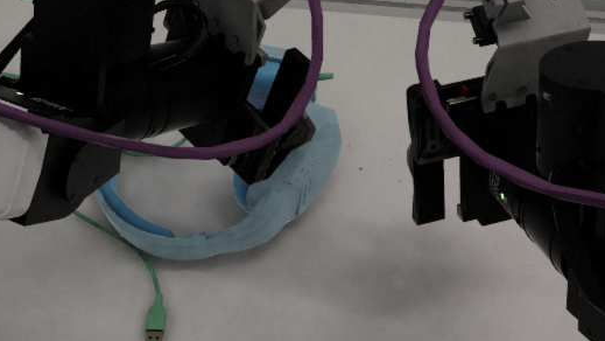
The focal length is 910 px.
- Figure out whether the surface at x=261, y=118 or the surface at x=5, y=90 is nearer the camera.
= surface at x=5, y=90
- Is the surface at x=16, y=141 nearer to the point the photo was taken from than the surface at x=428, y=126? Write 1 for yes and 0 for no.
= 1
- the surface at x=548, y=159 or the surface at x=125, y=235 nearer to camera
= surface at x=548, y=159
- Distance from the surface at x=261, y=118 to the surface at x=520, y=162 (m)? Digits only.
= 0.174
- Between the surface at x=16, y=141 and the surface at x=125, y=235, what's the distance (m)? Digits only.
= 0.311
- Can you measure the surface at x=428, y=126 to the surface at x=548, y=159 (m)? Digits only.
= 0.109
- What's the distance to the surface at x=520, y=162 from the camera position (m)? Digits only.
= 0.530
